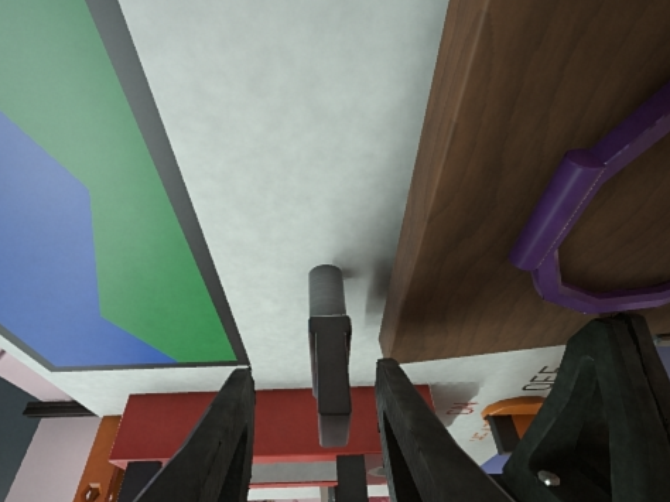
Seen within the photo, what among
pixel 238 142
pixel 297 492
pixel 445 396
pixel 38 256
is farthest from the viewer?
pixel 297 492

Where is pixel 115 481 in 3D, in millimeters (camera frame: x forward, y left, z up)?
(199, 132, -138)

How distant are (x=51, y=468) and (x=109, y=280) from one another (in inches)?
37.18

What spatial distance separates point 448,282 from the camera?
0.098m

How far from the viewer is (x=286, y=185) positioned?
9.7 centimetres

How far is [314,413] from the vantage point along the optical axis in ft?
0.612

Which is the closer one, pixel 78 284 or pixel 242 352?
pixel 78 284

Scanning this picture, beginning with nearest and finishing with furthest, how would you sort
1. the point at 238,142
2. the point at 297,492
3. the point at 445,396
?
1. the point at 238,142
2. the point at 445,396
3. the point at 297,492

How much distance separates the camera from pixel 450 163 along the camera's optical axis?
0.227 feet

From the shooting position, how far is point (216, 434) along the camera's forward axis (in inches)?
2.76

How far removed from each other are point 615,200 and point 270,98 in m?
0.079

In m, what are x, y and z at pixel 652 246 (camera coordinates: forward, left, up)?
(0.099, -0.082, 0.001)

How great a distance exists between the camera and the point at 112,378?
17.5 cm

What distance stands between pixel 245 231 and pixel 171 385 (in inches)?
4.95

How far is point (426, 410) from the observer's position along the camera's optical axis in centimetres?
7.6

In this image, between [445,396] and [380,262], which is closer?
[380,262]

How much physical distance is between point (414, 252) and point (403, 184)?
0.85 inches

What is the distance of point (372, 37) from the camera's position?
7.3cm

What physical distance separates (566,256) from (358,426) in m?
0.133

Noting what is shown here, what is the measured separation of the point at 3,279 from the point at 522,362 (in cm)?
22.4

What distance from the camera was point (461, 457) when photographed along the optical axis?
0.063 m

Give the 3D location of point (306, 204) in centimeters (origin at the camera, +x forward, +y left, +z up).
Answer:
(10.2, 0.9, 1.3)

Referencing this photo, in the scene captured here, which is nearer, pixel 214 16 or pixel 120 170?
pixel 214 16
